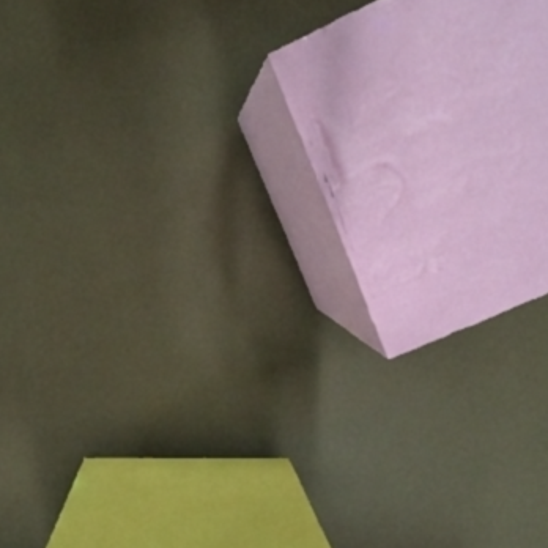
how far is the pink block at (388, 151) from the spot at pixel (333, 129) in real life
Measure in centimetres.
1.1 cm.
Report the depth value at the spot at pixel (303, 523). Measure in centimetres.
11.9 cm.
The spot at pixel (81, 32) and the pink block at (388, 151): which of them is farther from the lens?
The spot at pixel (81, 32).
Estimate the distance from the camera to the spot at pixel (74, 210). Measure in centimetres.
14.6 cm.
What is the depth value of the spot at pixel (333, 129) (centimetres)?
9.7 cm.
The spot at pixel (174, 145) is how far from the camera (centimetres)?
14.9 cm.
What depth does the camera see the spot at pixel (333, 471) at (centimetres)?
16.8 cm.
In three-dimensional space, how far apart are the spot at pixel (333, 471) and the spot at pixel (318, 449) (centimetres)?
0.9 cm.
